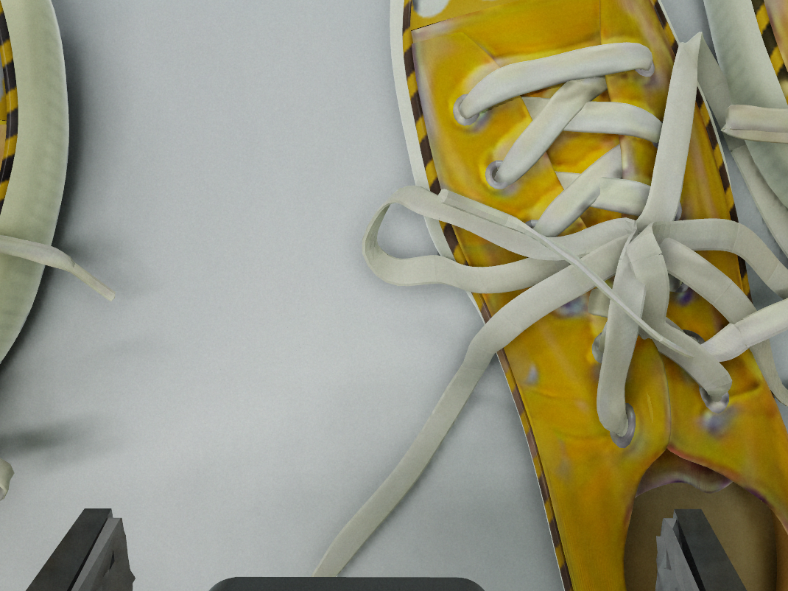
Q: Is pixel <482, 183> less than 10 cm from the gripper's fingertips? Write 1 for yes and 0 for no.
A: 0
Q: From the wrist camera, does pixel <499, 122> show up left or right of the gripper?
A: Right.
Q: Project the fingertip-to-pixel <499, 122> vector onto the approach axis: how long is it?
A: 11.5 cm.
